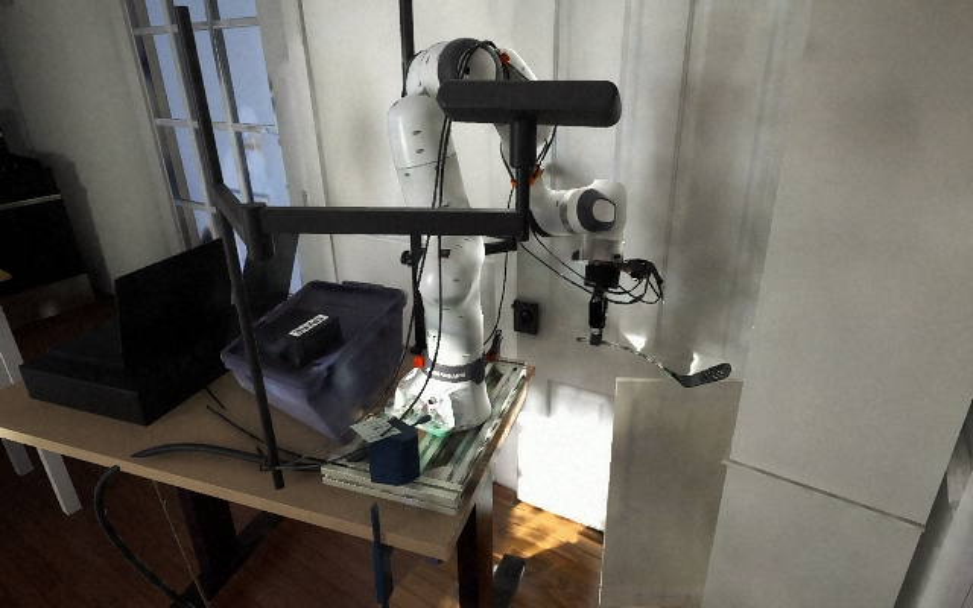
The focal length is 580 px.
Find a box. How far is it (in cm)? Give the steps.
Pixel: (316, 336)
Opposite edges: (265, 355), (336, 316)
Size in pixels = √((336 − 265)² + (355 − 316)²) = 81 px
Physical size ≈ 16.3 cm
Depth = focal length × physical size ÷ size in pixels = 580 × 16.3 ÷ 81 = 116.7 cm
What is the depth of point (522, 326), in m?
1.799
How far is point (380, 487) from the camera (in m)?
1.030
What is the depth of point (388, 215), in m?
0.578
